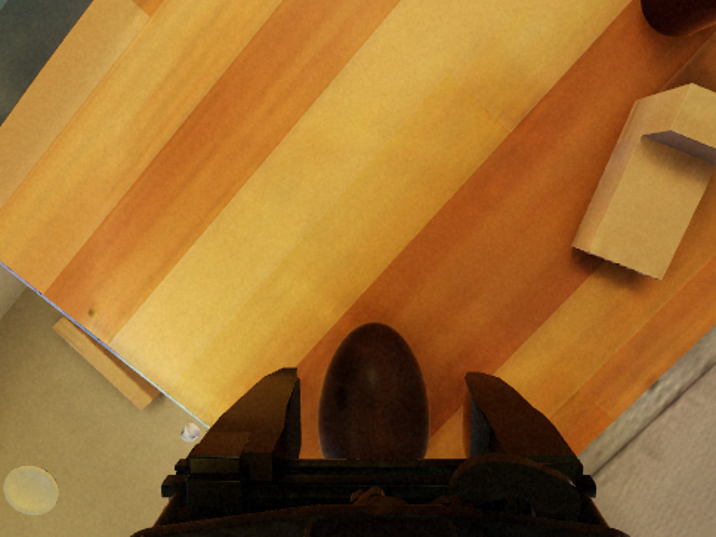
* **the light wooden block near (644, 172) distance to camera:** 149 mm.
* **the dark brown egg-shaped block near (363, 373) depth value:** 148 mm.
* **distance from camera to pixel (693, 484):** 140 mm.
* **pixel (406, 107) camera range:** 164 mm.
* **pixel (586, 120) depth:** 162 mm.
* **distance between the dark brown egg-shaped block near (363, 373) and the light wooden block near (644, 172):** 114 mm.
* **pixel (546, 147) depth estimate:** 164 mm.
